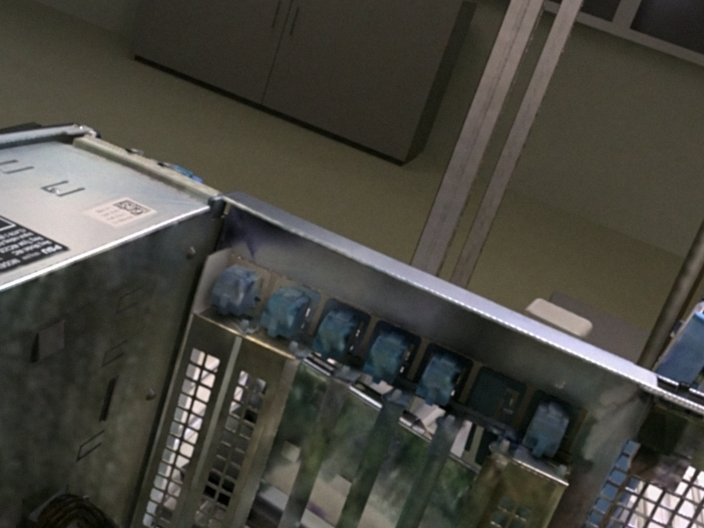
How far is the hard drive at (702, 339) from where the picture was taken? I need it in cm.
40.5 cm
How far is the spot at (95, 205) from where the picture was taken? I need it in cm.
28.0 cm
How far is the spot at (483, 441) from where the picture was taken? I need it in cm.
32.3 cm
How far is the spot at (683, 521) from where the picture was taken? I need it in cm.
58.2 cm
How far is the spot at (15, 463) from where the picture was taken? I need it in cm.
25.8 cm
